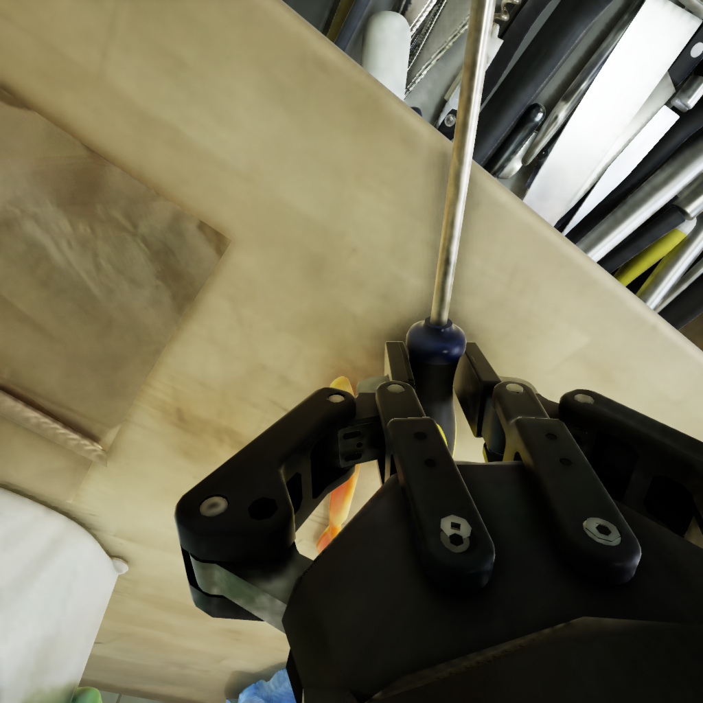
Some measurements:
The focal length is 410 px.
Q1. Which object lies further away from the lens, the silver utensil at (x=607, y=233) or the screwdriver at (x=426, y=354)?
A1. the silver utensil

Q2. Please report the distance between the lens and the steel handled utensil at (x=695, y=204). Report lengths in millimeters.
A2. 287 mm

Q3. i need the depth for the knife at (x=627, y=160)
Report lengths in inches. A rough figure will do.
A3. 11 in

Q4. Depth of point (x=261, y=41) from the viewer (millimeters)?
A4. 113 mm

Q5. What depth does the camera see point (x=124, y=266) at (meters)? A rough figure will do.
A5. 0.15 m

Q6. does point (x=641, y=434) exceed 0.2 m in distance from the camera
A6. no

